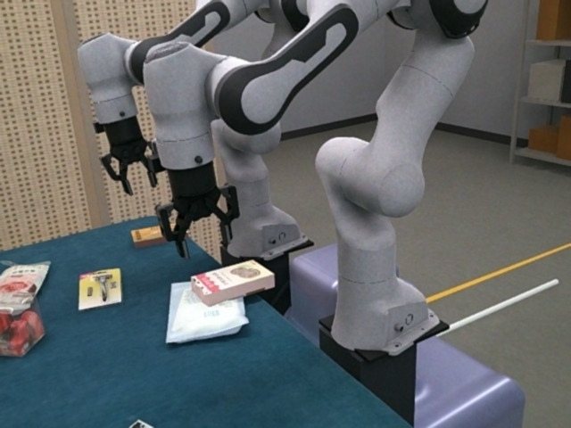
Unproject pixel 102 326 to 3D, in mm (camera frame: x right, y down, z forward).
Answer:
(-395, 243, 1218)

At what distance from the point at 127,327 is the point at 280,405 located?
42.4 cm

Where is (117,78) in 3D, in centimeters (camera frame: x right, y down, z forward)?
(-35.4, -28.7, 119.2)

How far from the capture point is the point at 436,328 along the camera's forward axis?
44.47 inches

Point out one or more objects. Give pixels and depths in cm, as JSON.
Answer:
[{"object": "white plastic bag", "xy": [190, 325], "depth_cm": 115.7}, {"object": "razor blister pack", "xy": [91, 292], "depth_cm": 134.4}]

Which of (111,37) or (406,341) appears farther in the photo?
(111,37)

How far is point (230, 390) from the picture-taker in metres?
1.00

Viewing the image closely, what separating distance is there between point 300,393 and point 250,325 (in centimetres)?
24.3

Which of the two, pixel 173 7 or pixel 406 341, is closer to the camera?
pixel 406 341

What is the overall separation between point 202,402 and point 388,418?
0.32m

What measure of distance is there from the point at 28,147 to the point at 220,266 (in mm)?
868

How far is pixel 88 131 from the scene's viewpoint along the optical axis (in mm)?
1948

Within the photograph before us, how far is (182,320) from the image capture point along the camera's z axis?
117.8cm

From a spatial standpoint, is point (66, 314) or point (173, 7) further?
point (173, 7)

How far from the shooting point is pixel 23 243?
1.94 m

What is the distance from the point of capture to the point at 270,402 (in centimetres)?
96.4

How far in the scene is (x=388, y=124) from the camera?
3.147 feet

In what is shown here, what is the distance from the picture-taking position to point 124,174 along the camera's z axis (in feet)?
4.15
